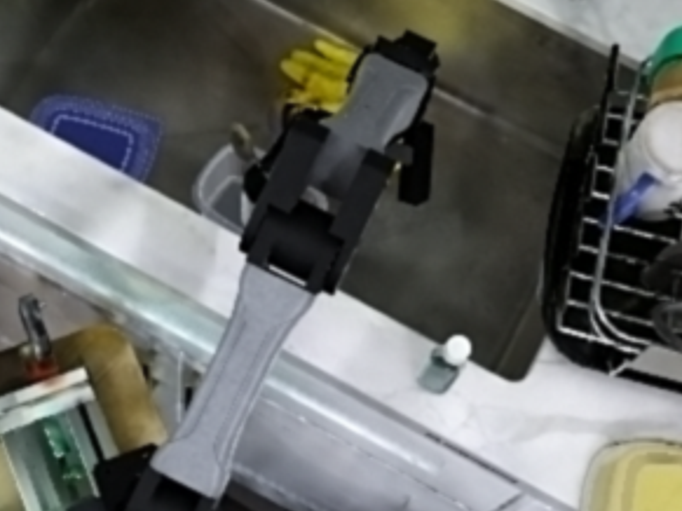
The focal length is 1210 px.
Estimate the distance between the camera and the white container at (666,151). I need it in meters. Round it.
About 1.2 metres from the camera.
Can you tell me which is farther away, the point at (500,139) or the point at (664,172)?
The point at (500,139) is more distant.
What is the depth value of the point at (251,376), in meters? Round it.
1.0 metres from the camera.
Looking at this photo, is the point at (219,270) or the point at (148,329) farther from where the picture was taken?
The point at (148,329), by depth.
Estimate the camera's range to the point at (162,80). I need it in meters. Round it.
It's 1.6 metres away.
